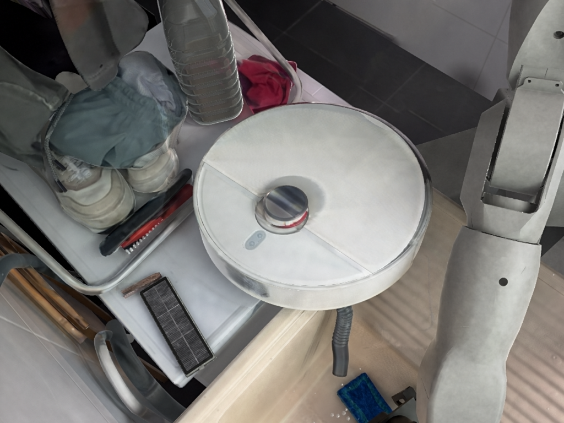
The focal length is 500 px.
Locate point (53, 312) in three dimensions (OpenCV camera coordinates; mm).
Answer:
(-410, 180, 901)

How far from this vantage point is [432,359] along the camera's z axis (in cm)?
65.0

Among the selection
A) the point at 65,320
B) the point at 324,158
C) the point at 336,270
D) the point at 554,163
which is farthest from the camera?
the point at 65,320

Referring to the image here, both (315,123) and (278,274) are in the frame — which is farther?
(315,123)

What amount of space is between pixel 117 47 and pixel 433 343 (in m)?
0.61

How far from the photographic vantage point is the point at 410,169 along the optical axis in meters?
0.75

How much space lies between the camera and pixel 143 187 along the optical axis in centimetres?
84.7

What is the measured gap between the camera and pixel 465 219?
80.3cm

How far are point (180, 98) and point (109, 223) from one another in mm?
235

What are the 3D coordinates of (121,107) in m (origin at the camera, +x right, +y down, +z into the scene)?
(-0.248, -0.161, 0.778)

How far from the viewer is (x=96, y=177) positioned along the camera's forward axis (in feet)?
2.70

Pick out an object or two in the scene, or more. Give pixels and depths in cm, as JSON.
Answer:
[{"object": "white robot vacuum", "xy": [274, 202], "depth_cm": 69.9}, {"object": "grey plastic bottle", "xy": [194, 57], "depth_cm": 76.4}]

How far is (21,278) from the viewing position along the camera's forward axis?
2.920ft

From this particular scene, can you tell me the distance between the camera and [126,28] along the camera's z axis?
728mm

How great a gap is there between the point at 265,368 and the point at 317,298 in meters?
0.14

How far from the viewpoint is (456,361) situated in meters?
0.62

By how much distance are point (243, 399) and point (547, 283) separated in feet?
1.57

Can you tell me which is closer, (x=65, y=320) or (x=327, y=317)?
(x=327, y=317)
